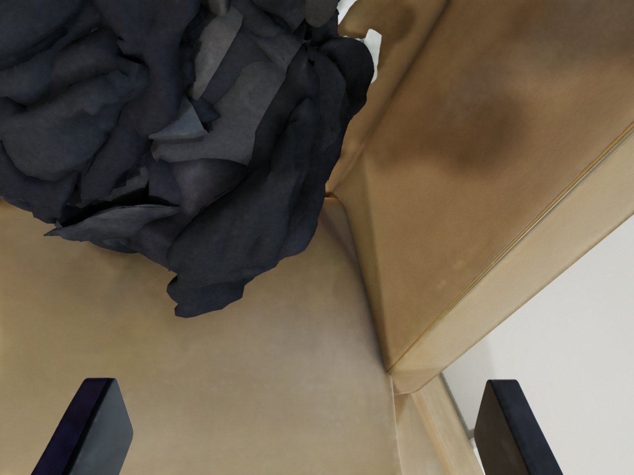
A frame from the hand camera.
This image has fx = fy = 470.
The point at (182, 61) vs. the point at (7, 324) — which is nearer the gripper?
Between the point at (182, 61) and the point at (7, 324), the closer to the fingers is the point at (182, 61).

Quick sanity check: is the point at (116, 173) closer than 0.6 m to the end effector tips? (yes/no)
Yes

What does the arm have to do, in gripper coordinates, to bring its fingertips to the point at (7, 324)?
In gripper coordinates, the offset from the fingertips to the point at (7, 324) is 0.287 m to the left, 0.198 m down and 0.245 m forward.

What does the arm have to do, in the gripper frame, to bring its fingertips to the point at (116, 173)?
In the end effector's own frame, reaching the point at (116, 173) takes a move of 0.137 m to the left, 0.033 m down and 0.214 m forward.

